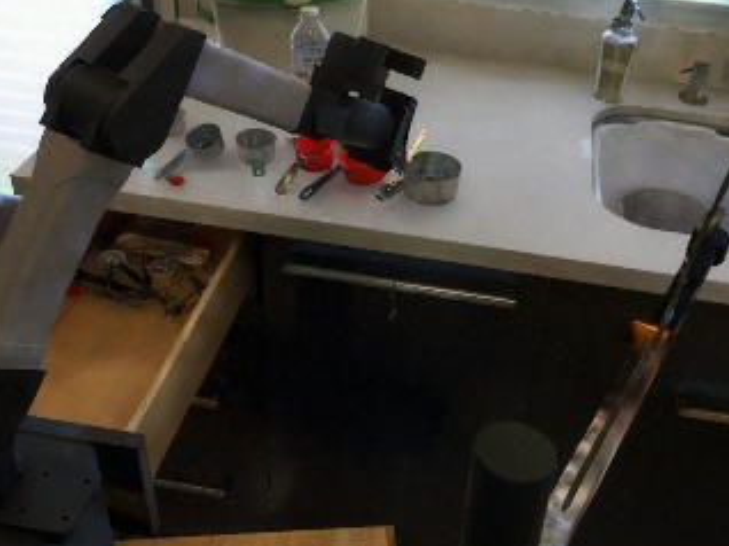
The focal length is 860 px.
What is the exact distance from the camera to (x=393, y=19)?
1640 mm

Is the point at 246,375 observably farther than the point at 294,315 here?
Yes

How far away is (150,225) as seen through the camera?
4.646 ft

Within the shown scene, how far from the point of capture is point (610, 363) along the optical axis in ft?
4.116

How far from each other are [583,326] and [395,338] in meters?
0.281

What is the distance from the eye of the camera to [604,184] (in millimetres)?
1543

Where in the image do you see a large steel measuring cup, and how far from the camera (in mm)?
(429,184), 1196 mm

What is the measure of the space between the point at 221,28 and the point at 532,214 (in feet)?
1.896

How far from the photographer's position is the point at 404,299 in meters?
1.258

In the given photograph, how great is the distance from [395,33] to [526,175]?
0.514m

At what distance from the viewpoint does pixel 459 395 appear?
135.5cm

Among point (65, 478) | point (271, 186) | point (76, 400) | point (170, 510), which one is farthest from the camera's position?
point (170, 510)

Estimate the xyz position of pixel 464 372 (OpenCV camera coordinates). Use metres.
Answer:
(0.154, 0.152, 1.323)

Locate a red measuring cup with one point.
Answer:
(317, 152)

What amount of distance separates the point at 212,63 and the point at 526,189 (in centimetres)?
62.8

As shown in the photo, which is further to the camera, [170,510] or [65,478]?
[170,510]

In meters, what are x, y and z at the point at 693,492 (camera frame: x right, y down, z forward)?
(0.531, 0.353, 1.380)

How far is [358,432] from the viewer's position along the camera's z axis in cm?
145.4

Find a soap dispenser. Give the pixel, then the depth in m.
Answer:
(615, 56), 1.445 m

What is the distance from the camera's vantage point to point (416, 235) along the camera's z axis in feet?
3.832
